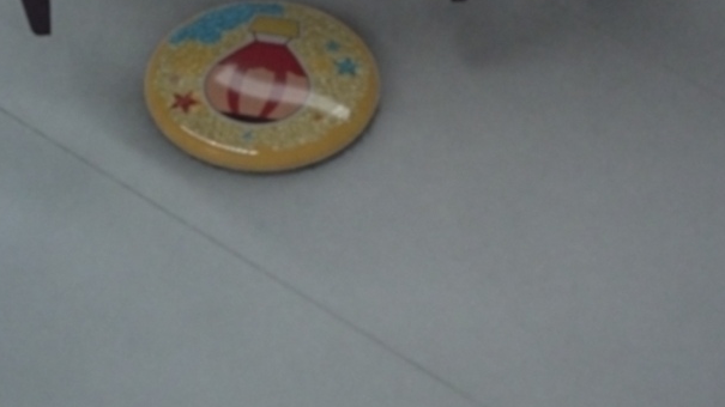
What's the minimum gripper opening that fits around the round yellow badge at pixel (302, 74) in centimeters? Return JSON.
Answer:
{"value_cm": 4.4}
